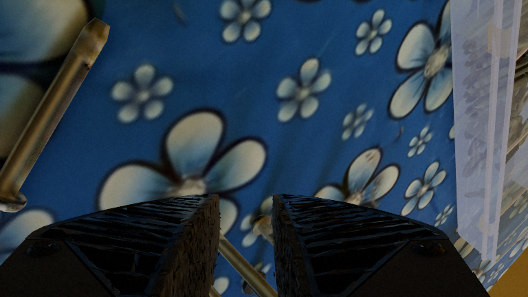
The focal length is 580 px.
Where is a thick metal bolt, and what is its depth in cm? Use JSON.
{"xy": [51, 115], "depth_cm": 12.8}
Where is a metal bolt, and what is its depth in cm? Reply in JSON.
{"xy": [238, 262], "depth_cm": 18.4}
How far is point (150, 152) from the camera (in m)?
0.16
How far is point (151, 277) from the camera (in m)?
0.08
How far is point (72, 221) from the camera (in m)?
0.11
